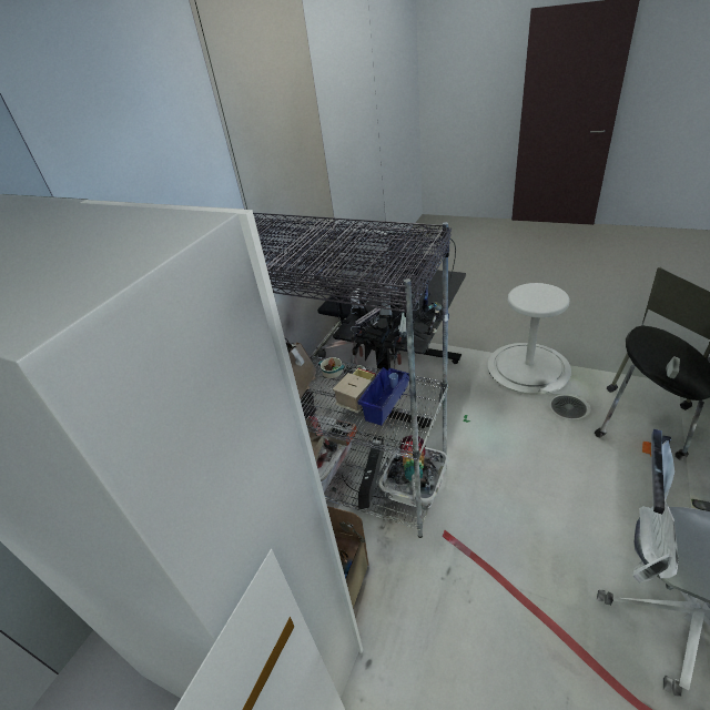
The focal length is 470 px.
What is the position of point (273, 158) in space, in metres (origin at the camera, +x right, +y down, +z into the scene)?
(-0.545, -1.316, 3.148)

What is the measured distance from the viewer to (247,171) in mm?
2936

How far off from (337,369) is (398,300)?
1.047 m

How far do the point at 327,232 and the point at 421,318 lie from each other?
3.530 feet

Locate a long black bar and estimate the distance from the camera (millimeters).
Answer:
(366, 488), 2631 millimeters

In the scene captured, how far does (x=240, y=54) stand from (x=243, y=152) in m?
0.517

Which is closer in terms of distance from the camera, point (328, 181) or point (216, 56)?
point (216, 56)

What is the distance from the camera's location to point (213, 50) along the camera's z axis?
99.13 inches

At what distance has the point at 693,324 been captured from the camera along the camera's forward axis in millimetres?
2723

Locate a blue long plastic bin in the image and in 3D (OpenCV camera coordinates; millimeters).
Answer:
(385, 395), at (164, 218, 2536)

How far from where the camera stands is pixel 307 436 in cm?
130.8

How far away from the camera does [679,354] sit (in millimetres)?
2748

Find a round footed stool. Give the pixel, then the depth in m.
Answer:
(549,375), 3.480 m

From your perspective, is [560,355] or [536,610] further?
[560,355]

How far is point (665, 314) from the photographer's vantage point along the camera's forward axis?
277.4 cm

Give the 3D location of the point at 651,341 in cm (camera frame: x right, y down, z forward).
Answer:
(174.8, -8.2, 277.4)

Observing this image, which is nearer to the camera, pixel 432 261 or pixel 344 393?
pixel 432 261

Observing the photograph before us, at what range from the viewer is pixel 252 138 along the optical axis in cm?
292.1

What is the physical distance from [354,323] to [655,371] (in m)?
1.752

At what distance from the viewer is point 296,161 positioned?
3.402 meters
